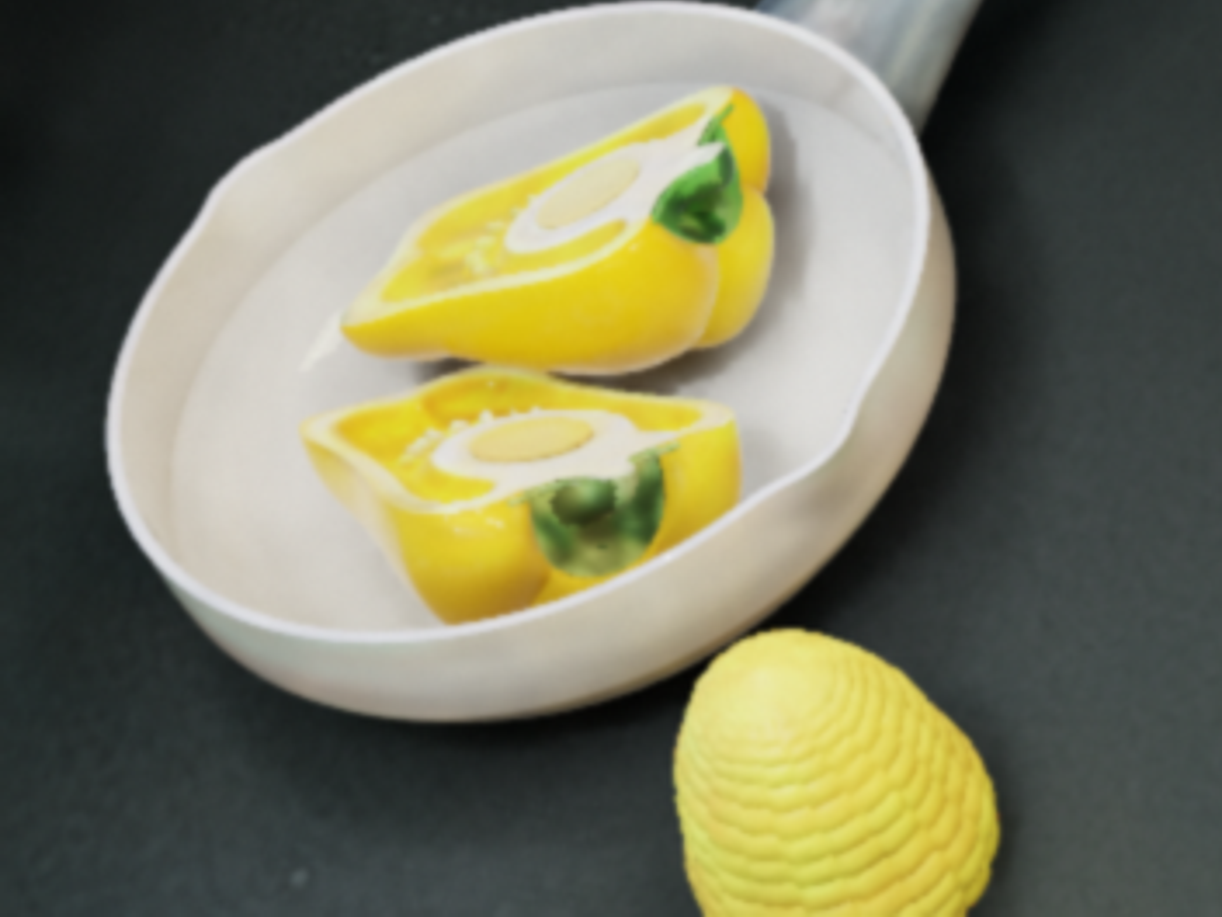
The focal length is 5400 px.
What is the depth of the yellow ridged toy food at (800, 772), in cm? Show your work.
True size ≈ 3.9 cm
Edges: (673, 772), (985, 772)
Apparent size = 985 - 673 = 312 px
Depth = focal length × true size / apparent size = 5400 × 3.9 / 312 = 67.5 cm
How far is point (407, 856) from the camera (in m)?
0.696
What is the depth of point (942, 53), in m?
0.743
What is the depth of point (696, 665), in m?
0.706
